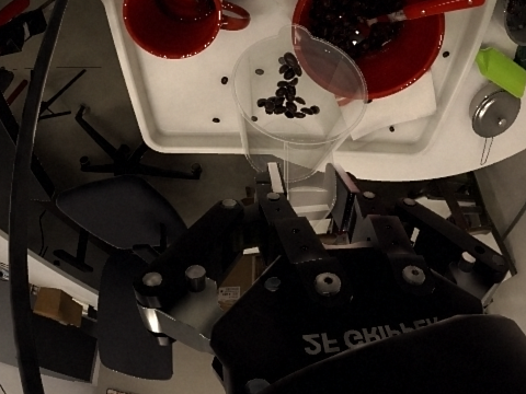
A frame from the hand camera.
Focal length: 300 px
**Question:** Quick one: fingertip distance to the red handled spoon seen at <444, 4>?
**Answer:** 8.8 inches

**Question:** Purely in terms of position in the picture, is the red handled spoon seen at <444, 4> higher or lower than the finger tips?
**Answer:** higher

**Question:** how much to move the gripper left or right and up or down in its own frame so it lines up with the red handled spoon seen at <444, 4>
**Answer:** right by 6.0 inches and up by 5.1 inches

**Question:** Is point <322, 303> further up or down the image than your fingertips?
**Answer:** down

